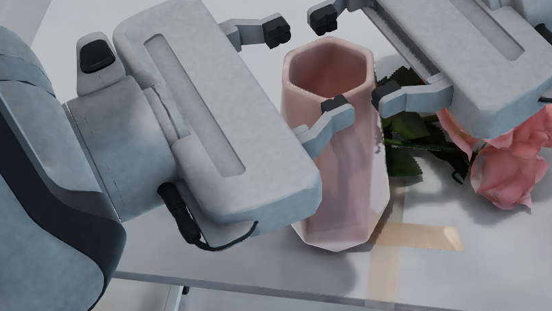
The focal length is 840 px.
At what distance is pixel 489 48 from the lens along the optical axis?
0.571 m

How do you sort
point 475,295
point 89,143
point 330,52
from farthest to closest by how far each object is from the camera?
1. point 475,295
2. point 330,52
3. point 89,143

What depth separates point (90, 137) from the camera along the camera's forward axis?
51.2cm

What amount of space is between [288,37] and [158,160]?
152mm

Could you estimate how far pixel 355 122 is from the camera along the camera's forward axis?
0.598 m

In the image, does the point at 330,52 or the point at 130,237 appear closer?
the point at 330,52

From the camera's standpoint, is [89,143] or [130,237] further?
[130,237]

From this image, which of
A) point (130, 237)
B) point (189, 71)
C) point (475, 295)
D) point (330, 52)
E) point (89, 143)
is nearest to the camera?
point (89, 143)

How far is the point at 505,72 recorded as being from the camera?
55.7 centimetres

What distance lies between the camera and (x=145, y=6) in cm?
94.2

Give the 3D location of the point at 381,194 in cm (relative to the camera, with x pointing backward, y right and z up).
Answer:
(-69.4, 8.7, -3.2)

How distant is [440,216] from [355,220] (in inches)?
4.13

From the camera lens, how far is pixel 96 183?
0.433m

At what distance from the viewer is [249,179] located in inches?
20.10

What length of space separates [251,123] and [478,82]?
0.151 metres

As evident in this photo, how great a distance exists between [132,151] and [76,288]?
132mm

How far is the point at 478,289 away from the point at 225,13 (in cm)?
41.5

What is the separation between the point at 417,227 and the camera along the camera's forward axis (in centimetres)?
74.1

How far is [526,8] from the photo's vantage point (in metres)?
0.587

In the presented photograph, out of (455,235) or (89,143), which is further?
(455,235)

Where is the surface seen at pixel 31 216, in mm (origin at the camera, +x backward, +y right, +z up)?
(-364, -107, -26)

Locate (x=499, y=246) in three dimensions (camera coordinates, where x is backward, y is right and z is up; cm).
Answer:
(-72.3, 19.2, -7.8)

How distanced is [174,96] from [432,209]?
294 mm
